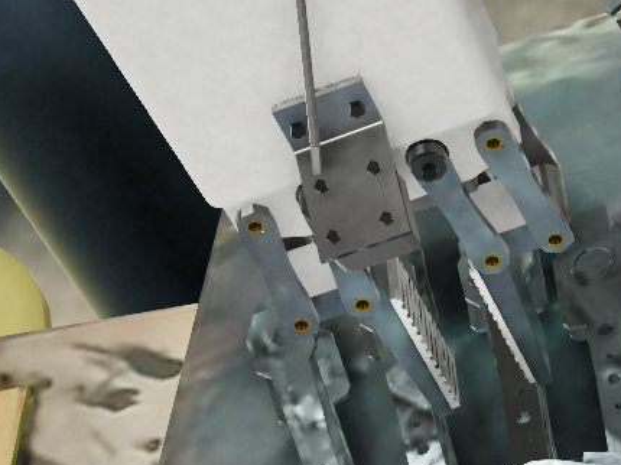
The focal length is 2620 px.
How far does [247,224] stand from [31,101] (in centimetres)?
57.3

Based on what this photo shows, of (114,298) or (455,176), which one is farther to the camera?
(114,298)

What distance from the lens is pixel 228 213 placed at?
77.5 centimetres

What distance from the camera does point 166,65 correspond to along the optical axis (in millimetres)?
724

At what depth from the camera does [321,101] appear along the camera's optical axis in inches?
28.83

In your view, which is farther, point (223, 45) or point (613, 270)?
point (613, 270)

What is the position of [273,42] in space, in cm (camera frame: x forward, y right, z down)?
(72.1, -1.0, -5.2)

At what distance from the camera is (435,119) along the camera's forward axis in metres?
0.744

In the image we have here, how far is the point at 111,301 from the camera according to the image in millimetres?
1444

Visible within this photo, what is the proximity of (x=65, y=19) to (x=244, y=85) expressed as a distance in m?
0.581

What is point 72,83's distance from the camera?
132.2 cm

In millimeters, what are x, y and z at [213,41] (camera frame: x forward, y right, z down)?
(719, -27, -52)

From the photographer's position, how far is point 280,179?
0.756 metres

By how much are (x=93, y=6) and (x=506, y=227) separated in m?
0.153

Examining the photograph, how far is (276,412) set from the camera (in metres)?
0.923

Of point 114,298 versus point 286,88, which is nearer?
point 286,88

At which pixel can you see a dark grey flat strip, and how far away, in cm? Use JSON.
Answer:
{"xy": [600, 276], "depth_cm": 89.1}

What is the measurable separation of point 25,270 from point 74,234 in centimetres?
44.4
